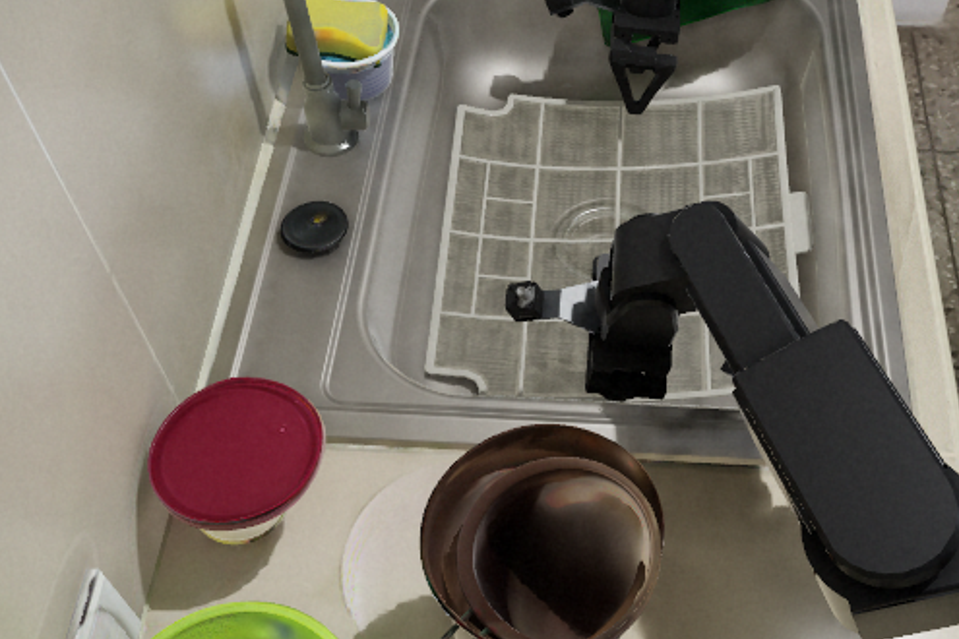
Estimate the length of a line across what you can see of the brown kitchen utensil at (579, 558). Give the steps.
True size ≈ 12.0 cm
Opposite edges: (455, 558), (660, 558)
Apparent size = 660 - 455 = 205 px
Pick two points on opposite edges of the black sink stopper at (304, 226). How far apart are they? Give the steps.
True size ≈ 5.9 cm
Opposite edges: (280, 226), (348, 226)
Apparent size = 348 - 280 = 68 px
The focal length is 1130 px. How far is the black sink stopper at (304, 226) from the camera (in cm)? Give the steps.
Distance = focal length * true size / apparent size = 1130 * 5.9 / 68 = 98.0 cm
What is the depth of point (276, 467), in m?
0.786
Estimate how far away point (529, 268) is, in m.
1.129
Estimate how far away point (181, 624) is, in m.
0.735
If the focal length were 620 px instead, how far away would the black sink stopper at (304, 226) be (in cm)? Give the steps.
Distance = focal length * true size / apparent size = 620 * 5.9 / 68 = 53.8 cm
